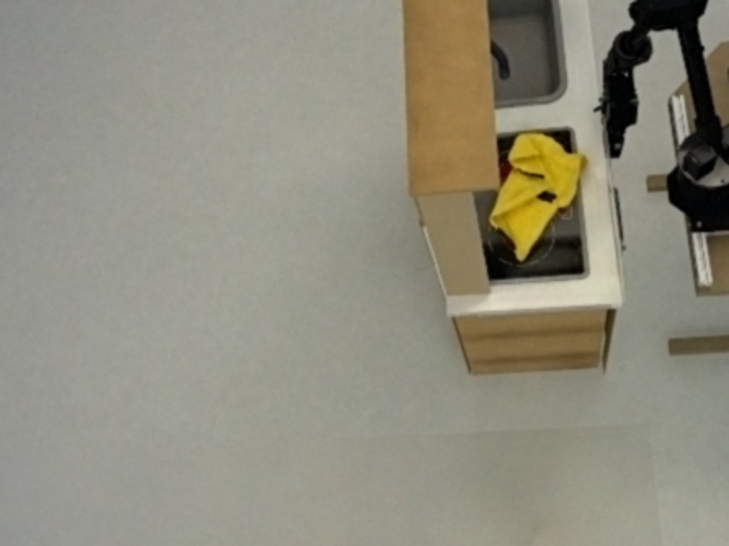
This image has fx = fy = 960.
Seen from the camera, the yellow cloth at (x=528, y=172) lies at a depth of 1.60 metres.
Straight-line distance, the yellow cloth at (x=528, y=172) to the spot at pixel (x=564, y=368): 0.59 metres.
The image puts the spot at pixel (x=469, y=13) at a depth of 1.26 metres.
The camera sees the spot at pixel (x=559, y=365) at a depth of 2.00 metres.
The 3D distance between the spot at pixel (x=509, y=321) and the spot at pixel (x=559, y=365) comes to 0.34 metres.
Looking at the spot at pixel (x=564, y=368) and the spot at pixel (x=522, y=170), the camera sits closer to the spot at pixel (x=522, y=170).
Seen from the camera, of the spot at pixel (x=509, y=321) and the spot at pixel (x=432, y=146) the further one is the spot at pixel (x=509, y=321).
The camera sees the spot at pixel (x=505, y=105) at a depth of 1.68 metres.
